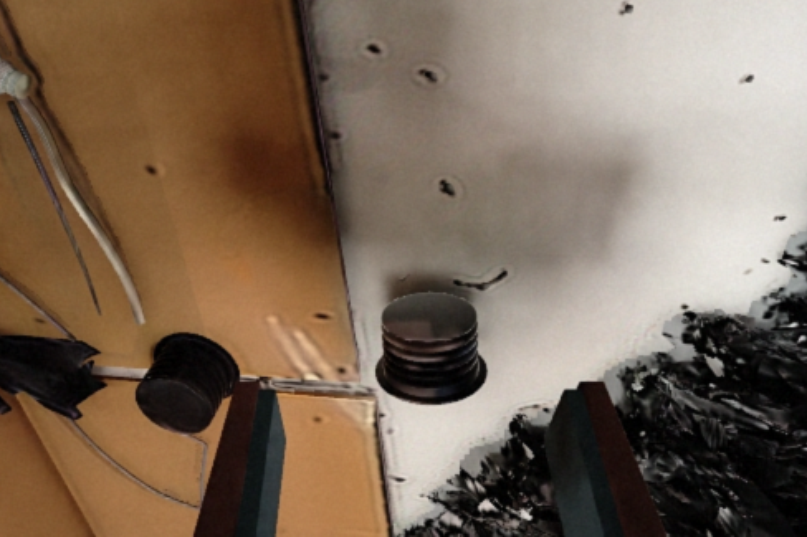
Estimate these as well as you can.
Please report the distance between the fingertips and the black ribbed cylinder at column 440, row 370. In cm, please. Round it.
7 cm
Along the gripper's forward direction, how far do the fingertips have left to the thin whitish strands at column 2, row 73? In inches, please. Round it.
4 in
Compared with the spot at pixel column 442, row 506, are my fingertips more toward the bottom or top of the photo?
top
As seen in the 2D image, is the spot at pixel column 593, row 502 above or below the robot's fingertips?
below
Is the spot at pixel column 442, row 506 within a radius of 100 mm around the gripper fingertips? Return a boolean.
false
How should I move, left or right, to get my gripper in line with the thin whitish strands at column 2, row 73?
left
